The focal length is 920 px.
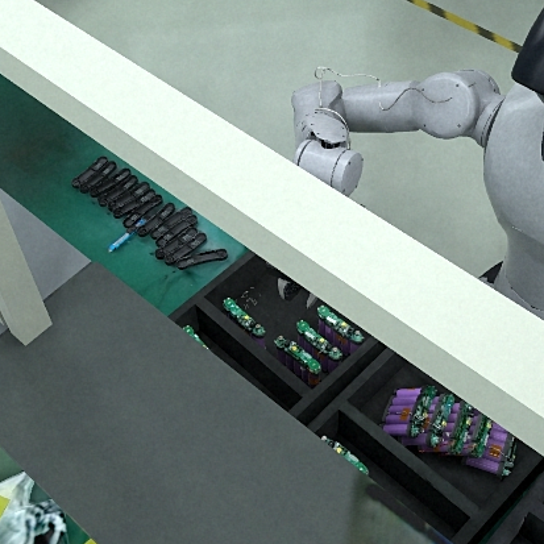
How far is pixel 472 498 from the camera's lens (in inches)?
69.20

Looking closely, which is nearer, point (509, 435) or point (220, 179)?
point (220, 179)

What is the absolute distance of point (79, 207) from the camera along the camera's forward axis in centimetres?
226.4

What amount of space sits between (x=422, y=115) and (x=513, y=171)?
216mm

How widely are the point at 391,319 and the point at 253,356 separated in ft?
4.129

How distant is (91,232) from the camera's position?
2.214 m

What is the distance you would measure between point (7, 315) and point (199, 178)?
0.908 m

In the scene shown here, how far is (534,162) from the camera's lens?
147.2 centimetres

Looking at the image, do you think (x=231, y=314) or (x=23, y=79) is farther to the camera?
(x=231, y=314)

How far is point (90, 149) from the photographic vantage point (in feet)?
7.816

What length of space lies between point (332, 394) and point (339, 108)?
1.848ft

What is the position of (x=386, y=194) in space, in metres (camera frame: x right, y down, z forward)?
(0.394, -0.268, 3.192)

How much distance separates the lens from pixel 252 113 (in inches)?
136.40

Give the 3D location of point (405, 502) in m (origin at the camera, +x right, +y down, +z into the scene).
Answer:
(0.254, 0.441, 1.757)

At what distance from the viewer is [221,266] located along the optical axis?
2.136m

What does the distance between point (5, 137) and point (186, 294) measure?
734 mm

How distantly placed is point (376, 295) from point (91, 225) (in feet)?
5.549

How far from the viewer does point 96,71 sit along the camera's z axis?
2.514 ft

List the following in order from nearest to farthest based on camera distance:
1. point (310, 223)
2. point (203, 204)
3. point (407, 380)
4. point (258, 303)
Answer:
1. point (310, 223)
2. point (203, 204)
3. point (407, 380)
4. point (258, 303)

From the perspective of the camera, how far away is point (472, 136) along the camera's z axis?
1627mm

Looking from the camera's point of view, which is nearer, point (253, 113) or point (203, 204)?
point (203, 204)

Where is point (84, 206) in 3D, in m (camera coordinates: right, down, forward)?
(-0.465, -0.164, 2.265)

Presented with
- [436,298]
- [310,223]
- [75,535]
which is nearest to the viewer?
[436,298]
